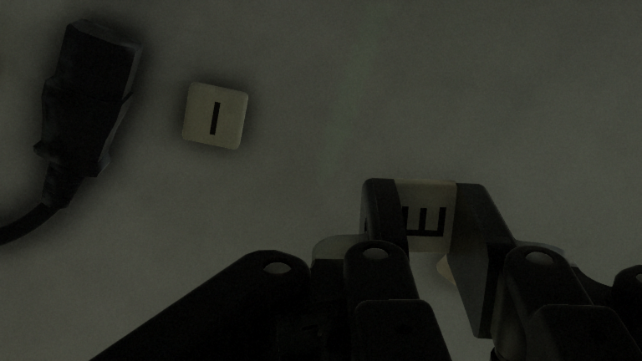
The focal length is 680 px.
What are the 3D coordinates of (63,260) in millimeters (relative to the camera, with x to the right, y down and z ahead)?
(-92, 28, 243)

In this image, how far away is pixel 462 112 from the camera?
0.223 metres

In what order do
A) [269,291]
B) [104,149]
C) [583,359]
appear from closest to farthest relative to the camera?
[583,359], [269,291], [104,149]

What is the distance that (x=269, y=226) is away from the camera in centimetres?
23.7

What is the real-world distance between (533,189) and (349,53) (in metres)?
0.078

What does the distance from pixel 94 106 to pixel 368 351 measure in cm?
14.1

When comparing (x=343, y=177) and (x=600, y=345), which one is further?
(x=343, y=177)

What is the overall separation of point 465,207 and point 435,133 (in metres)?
0.071

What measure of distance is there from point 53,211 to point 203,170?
5.1cm

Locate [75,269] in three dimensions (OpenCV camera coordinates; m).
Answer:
(-0.088, 0.032, 0.244)

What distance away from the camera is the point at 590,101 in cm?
22.1

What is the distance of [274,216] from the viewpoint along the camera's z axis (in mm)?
236

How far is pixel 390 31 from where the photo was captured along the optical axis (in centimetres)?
21.3

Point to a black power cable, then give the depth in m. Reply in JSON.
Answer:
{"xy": [95, 76], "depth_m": 0.200}

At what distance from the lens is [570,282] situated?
118 millimetres

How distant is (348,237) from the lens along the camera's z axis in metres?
0.143

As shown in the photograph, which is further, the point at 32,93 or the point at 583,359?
the point at 32,93

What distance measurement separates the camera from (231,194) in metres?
0.233
